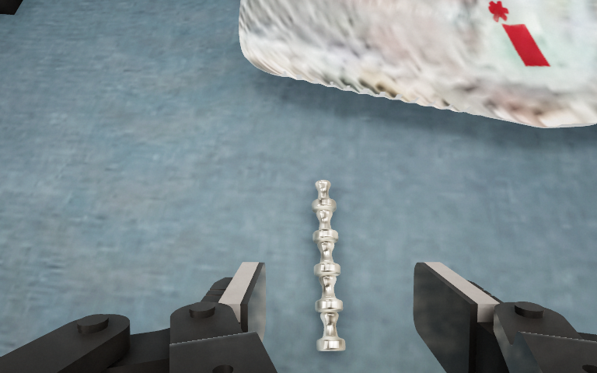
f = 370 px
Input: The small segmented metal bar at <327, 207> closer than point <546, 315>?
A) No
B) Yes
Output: A
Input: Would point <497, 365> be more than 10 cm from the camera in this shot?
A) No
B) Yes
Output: A
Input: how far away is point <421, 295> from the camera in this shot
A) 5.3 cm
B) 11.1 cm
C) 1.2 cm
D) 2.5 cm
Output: B
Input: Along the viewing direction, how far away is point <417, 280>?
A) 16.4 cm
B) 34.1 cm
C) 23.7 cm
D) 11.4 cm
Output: D
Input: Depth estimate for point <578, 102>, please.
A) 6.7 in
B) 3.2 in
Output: A
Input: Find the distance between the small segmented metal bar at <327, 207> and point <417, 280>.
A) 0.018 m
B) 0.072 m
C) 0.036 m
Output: B
